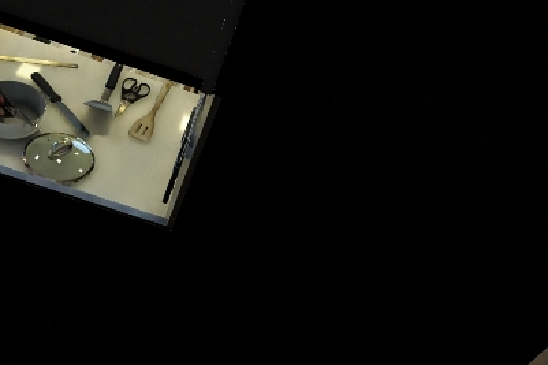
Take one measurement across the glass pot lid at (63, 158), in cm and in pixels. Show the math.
Real size ~ 18.2 cm
Endpoints: (25, 146), (92, 168)
Apparent size = sqrt((92 - 25)**2 + (168 - 146)**2) = 71 px
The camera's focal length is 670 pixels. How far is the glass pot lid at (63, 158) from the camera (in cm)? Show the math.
Depth = focal length * real size / apparent size = 670 * 18.2 / 71 = 171.7 cm
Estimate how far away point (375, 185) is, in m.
1.34
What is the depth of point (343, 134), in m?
1.28
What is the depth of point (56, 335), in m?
1.87
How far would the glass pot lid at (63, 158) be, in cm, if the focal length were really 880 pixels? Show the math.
Depth = focal length * real size / apparent size = 880 * 18.2 / 71 = 225.6 cm
